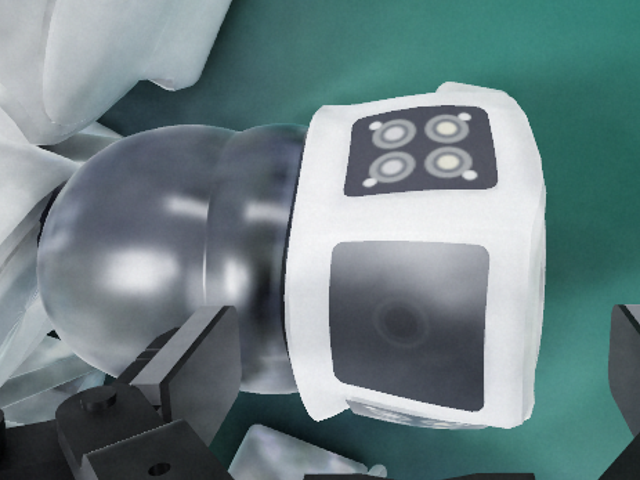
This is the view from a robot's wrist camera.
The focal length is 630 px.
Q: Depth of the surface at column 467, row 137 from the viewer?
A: 16.1 centimeters.
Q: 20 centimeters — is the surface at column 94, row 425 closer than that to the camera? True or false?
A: True.
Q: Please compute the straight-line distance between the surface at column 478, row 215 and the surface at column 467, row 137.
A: 2.7 centimeters.
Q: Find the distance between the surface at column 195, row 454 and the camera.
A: 8.5 centimeters.
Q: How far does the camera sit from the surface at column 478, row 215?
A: 14.5 centimeters.
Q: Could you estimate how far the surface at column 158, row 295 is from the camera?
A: 17.5 centimeters.
